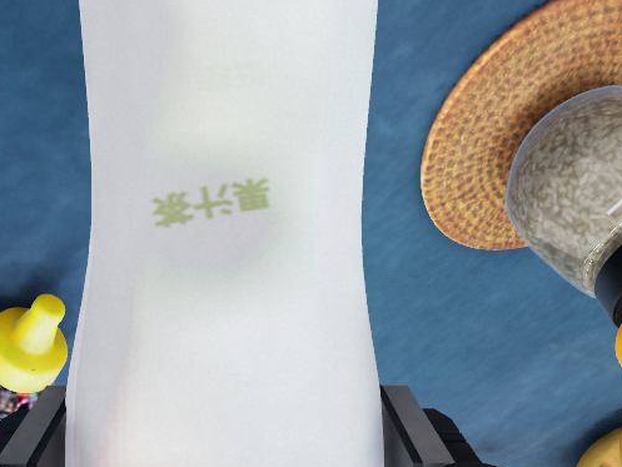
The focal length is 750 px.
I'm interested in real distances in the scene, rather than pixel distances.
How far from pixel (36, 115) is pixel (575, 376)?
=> 44.9 cm
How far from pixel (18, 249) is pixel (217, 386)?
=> 25.8 cm
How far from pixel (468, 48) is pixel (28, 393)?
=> 25.8 cm
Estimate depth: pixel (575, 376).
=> 58.3 cm
